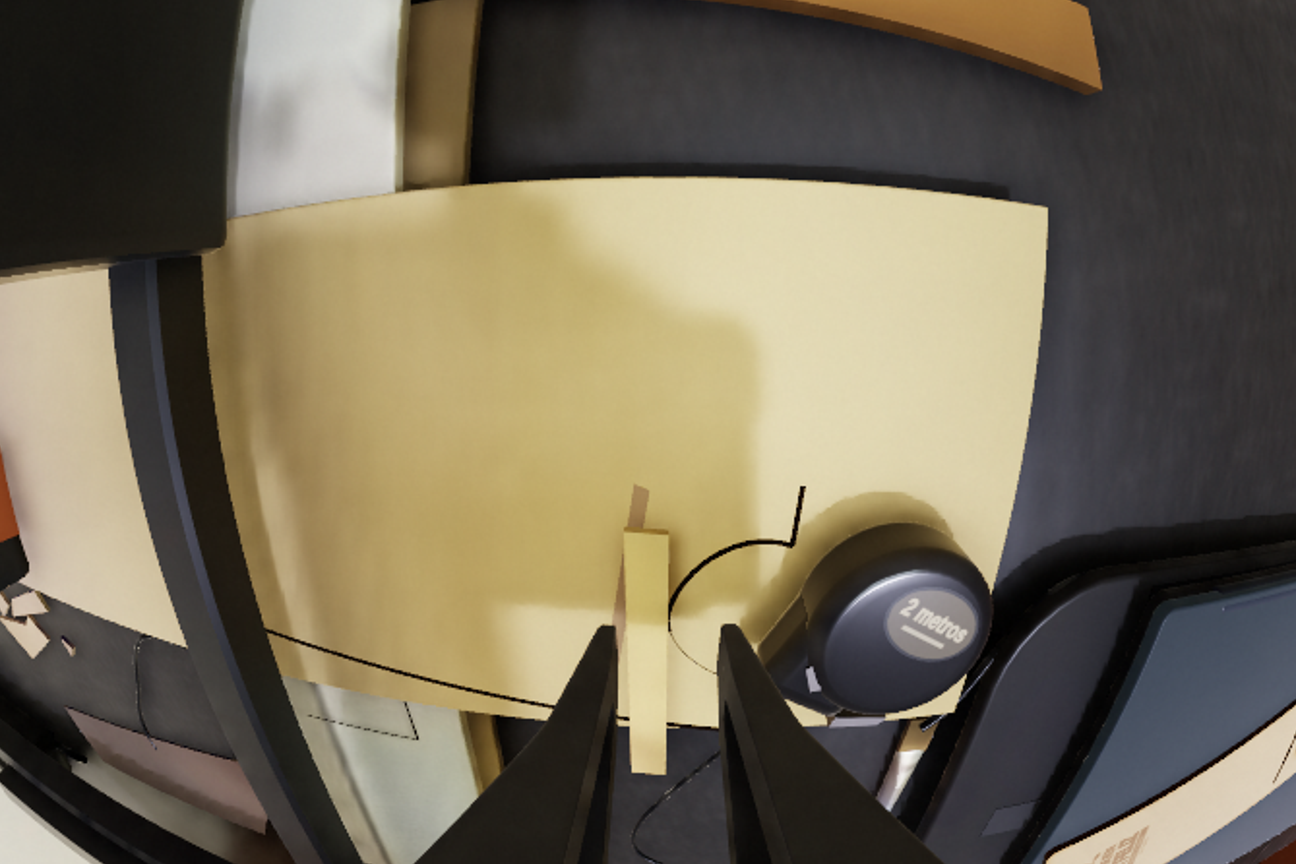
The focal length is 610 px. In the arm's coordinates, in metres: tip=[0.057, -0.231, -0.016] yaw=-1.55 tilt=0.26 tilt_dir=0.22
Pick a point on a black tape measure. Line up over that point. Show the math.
Black tape measure: at (936, 620)
Where the gripper would land: (672, 560)
Gap right in the picture ≈ 0.062 m
Gap up in the picture ≈ -0.005 m
Picture right, in the arm's axes = (cos(yaw), sin(yaw)) = (cos(-1.55), sin(-1.55)) = (0.021, -1.000)
Picture up, in the arm's axes = (-sin(yaw), cos(yaw)) = (1.000, 0.021)
Move = gap right × picture right + gap up × picture up = 0.062 × (0.021, -1.000) + (-0.005) × (1.000, 0.021) = (-0.004, -0.062) m
New position = tip + move = (0.057, -0.231) + (-0.004, -0.062) = (0.053, -0.293) m
Length of the move = √((-0.004)² + (-0.062)²) = 0.062 m
Lined up to begin with (within 0.02 m)? 0.062 ≥ 0.02, so no
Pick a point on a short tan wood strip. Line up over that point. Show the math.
Short tan wood strip: at (646, 688)
Where the gripper would land: (672, 560)
Gap right in the picture ≈ -0.007 m
Gap up in the picture ≈ -0.041 m
Picture right, in the arm's axes = (cos(yaw), sin(yaw)) = (cos(-1.55), sin(-1.55)) = (0.021, -1.000)
Picture up, in the arm's axes = (-sin(yaw), cos(yaw)) = (1.000, 0.021)
Move = gap right × picture right + gap up × picture up = -0.007 × (0.021, -1.000) + (-0.041) × (1.000, 0.021) = (-0.041, 0.006) m
New position = tip + move = (0.057, -0.231) + (-0.041, 0.006) = (0.016, -0.225) m
Length of the move = √((-0.041)² + 0.006²) = 0.041 m
Lined up to begin with (within 0.02 m)? 0.041 ≥ 0.02, so no
